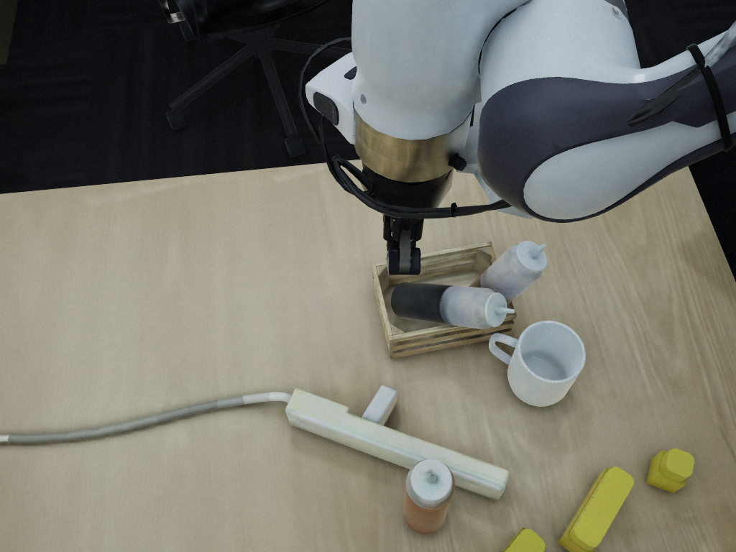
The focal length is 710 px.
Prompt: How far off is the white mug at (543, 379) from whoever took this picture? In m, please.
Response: The camera is 0.797 meters from the white mug at (543, 379).

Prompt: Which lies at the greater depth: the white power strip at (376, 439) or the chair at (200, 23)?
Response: The chair is the farther one.

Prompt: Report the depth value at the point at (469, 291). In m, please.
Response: Looks like 0.827 meters.

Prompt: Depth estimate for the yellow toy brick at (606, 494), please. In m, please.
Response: About 0.764 meters.

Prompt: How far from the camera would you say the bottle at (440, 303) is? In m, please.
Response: 0.847 meters.

